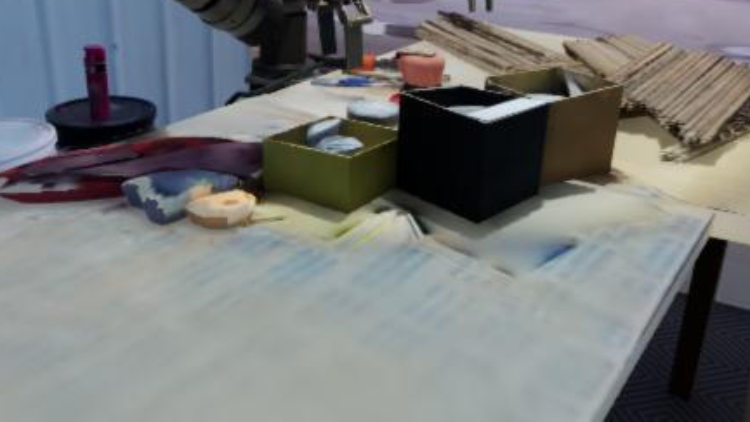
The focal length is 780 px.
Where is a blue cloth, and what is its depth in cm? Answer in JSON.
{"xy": [157, 188], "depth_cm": 87.6}
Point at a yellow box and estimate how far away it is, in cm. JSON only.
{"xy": [294, 167], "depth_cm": 93.5}
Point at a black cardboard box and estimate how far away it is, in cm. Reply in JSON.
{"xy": [438, 164], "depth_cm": 91.8}
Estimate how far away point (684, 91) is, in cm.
127.2
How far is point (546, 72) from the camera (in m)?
1.092
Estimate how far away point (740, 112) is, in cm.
121.6
